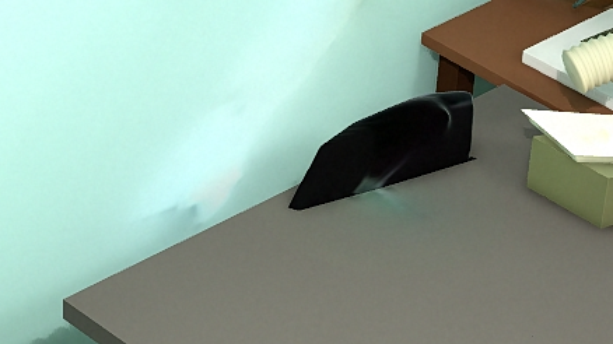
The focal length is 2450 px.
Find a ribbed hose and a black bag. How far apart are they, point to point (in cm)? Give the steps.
Ribbed hose: at (598, 55), depth ~ 330.8 cm
Black bag: at (385, 144), depth ~ 331.7 cm
Offset across the image ~ 31.1 cm
Depth offset = 331.7 - 330.8 = 0.9 cm
Distance = sqrt(offset across the image**2 + depth offset**2) = sqrt(31.1**2 + 0.9**2) = 31.1 cm
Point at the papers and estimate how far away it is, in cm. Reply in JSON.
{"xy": [588, 144], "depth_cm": 325.3}
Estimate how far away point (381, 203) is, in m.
3.286
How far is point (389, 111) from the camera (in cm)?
334.8
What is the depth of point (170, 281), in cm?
311.3
